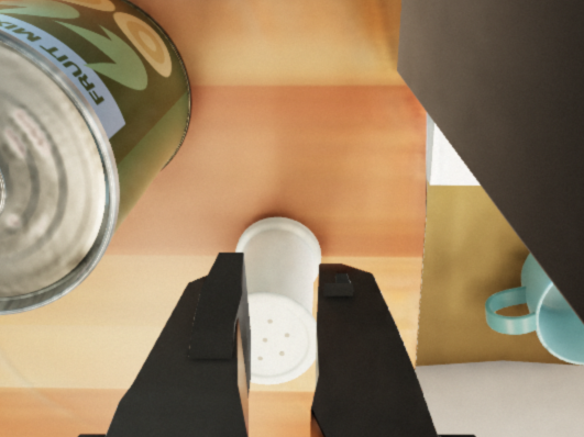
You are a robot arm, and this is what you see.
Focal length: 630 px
Q1. Need depth of the green can at (140, 125) from the camera. Answer in inches.
A1. 5.8 in

Q2. What distance separates the point at (317, 172) from the camera in inches?
A2. 8.1 in

Q3. Say how far the green can at (140, 125) is from the point at (448, 199). Answer in inches.
A3. 7.9 in

Q4. Taking the point at (176, 309) as the reference, how far behind it is the point at (448, 199) in depth in inches?
A4. 8.1 in

